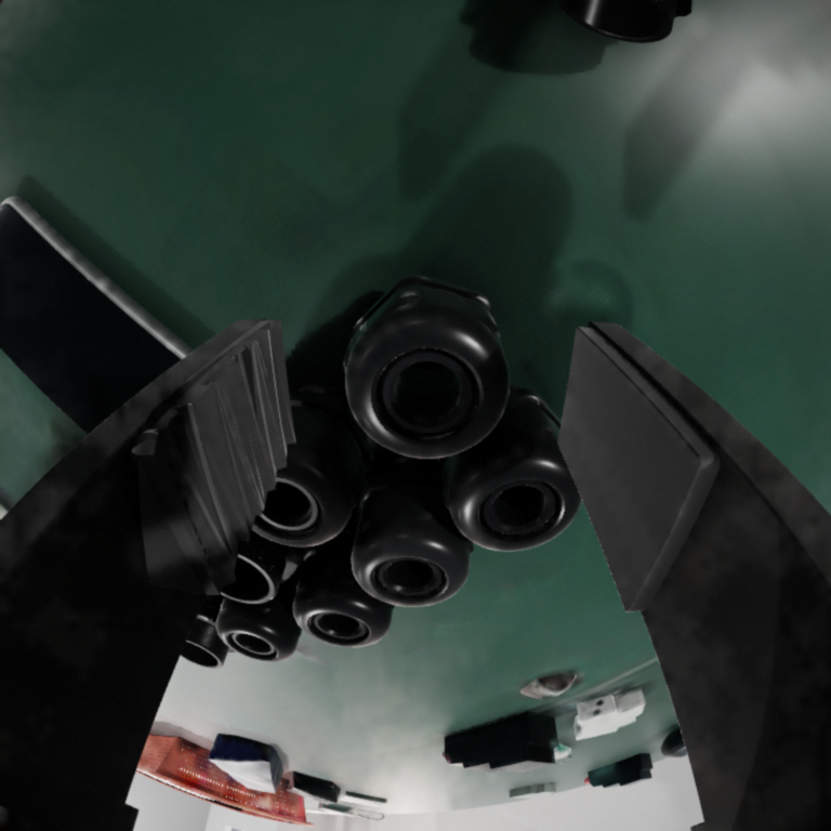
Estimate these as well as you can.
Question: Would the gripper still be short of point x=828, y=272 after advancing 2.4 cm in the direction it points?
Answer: yes

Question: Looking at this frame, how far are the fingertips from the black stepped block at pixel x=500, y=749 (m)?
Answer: 0.364 m

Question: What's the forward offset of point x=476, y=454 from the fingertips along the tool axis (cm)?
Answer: 1.3 cm

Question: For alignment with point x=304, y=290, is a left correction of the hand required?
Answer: yes

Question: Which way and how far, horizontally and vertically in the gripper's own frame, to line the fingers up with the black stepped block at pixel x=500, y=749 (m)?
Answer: 0.072 m right, then 0.356 m down

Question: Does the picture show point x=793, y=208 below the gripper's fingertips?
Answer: no

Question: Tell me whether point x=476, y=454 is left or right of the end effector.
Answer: right

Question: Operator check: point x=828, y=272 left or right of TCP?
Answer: right

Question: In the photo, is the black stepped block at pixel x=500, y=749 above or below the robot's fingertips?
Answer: below

